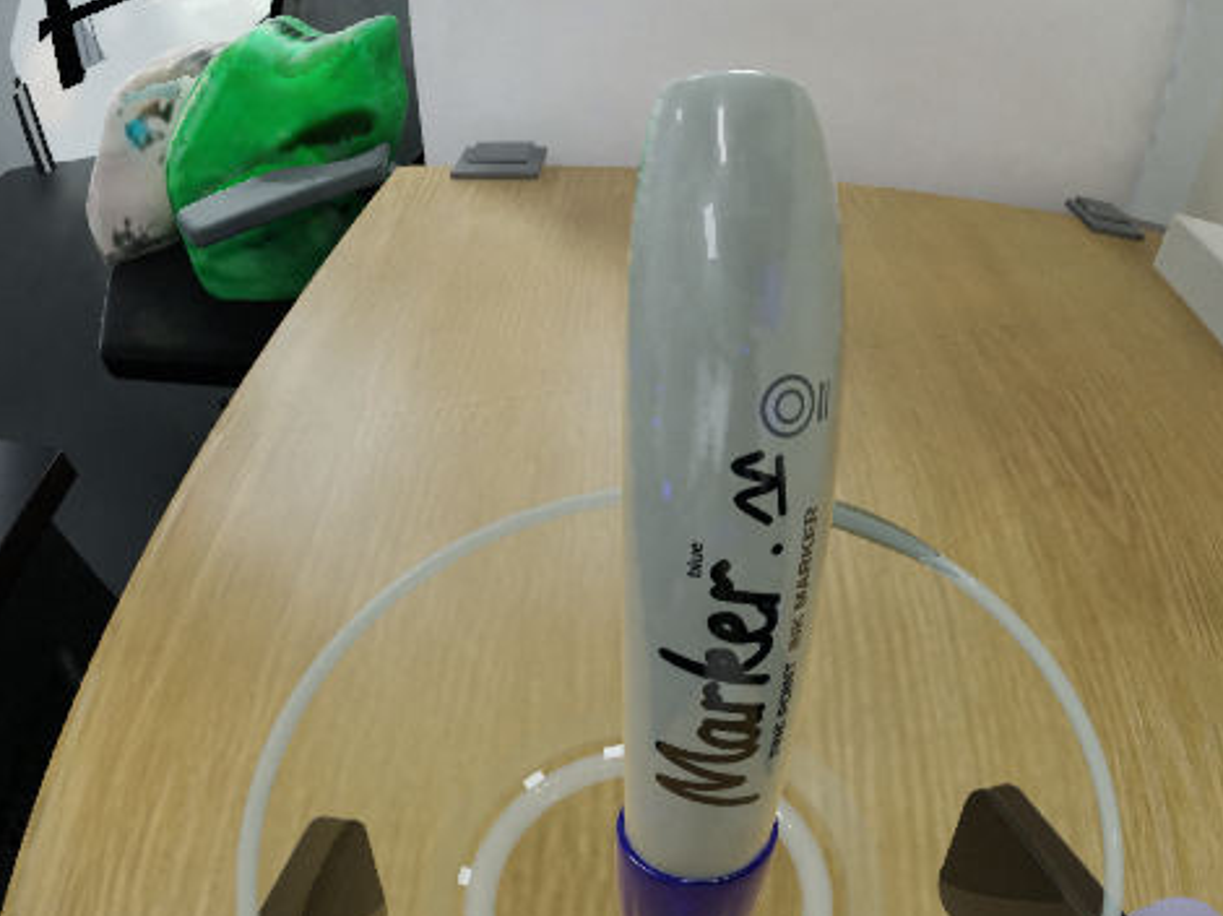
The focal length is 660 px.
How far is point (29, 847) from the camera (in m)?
0.12
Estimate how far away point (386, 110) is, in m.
0.77
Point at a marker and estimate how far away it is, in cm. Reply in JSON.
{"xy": [701, 391], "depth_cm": 5.0}
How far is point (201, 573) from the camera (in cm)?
22.2
